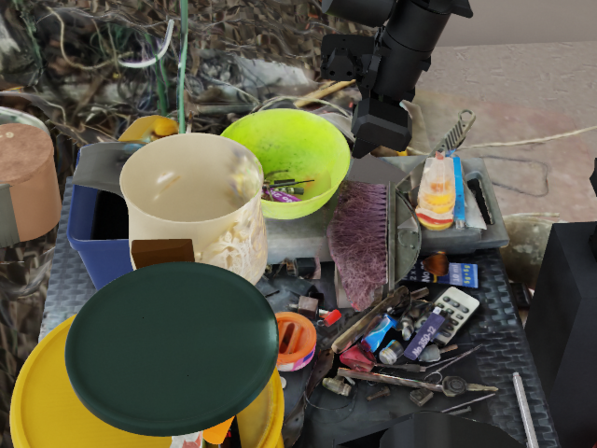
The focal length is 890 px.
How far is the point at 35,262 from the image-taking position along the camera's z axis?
1.956 metres

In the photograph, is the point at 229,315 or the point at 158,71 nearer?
the point at 229,315

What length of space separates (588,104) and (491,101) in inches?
11.05

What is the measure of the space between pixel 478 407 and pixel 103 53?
1.726 meters

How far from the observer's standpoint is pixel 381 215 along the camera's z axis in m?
1.147

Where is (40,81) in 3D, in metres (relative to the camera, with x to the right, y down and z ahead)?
(-0.704, -0.388, 2.435)

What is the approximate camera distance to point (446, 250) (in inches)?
46.16

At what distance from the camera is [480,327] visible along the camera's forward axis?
1.103 meters

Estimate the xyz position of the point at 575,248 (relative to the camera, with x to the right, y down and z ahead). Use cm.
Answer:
(37.6, 3.4, 121.4)

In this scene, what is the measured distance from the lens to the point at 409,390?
1040 mm

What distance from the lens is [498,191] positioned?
2.326 meters

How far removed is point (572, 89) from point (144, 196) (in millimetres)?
1984

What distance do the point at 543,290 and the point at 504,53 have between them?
1.633m

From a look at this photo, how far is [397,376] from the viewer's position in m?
1.054

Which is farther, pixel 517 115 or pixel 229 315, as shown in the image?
pixel 517 115

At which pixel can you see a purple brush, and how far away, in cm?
(369, 257), 110.9 cm

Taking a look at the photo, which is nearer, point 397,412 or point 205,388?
point 205,388

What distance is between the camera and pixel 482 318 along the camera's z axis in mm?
1113
